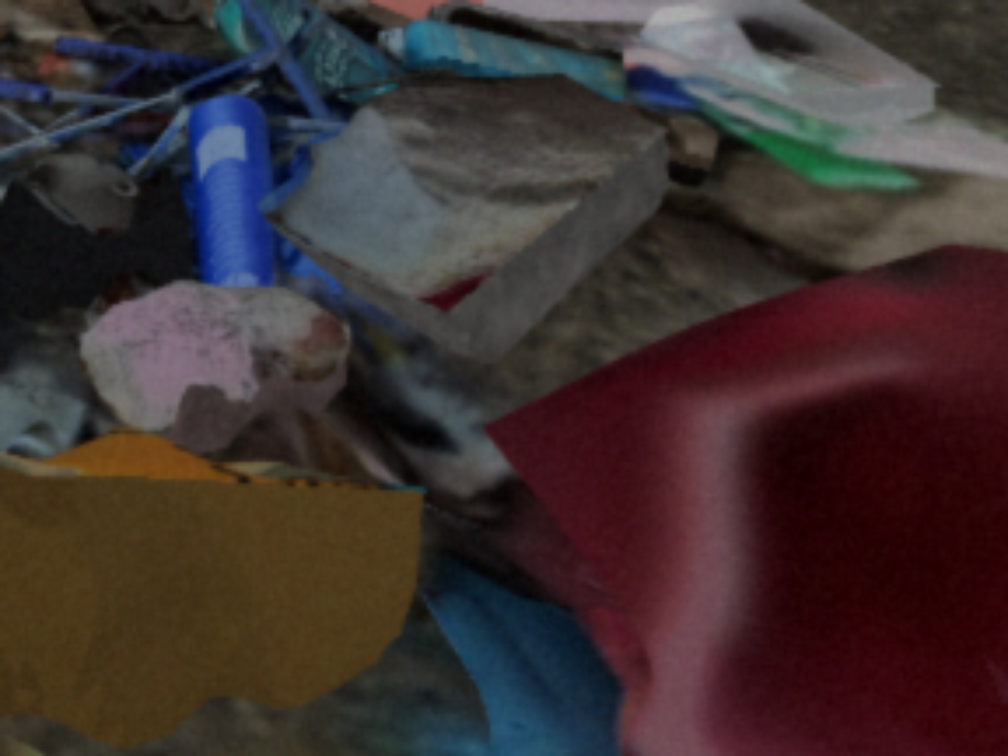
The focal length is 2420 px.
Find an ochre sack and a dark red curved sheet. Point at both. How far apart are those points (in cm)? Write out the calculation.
Ochre sack: at (194, 547), depth ~ 129.4 cm
Dark red curved sheet: at (999, 694), depth ~ 140.1 cm
Offset in the image plane ~ 46.5 cm
Depth offset = 140.1 - 129.4 = 10.7 cm
Straight-line distance = sqrt(offset in the image plane**2 + depth offset**2) = sqrt(46.5**2 + 10.7**2) = 47.7 cm
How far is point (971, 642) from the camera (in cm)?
142.2
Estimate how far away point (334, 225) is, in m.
1.72
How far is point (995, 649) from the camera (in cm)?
141.3
